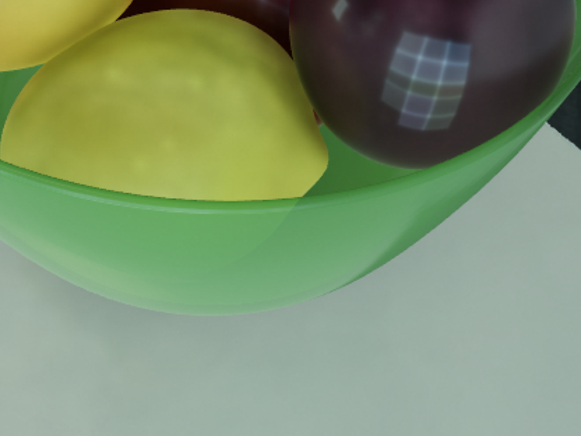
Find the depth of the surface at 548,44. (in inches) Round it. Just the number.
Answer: 6
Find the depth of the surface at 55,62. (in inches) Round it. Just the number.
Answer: 6
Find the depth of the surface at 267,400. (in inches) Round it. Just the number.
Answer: 8
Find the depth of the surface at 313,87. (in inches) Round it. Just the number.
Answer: 6
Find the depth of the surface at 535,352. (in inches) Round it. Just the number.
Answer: 8
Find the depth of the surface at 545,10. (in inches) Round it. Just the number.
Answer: 5
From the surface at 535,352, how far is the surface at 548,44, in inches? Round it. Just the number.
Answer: 4
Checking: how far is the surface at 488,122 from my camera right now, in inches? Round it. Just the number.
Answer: 6
